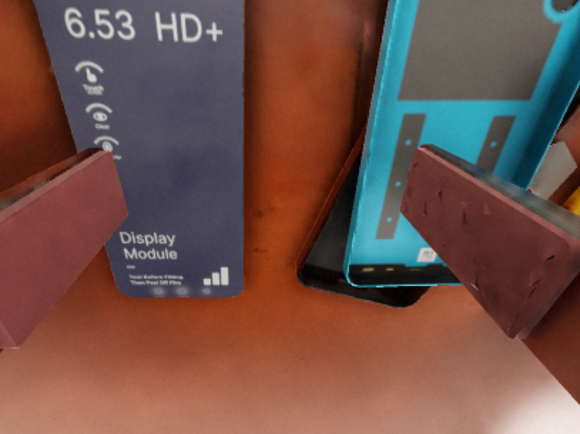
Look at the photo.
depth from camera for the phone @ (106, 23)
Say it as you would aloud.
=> eight centimetres
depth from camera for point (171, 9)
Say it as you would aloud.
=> eight centimetres
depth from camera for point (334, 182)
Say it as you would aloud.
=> fourteen centimetres
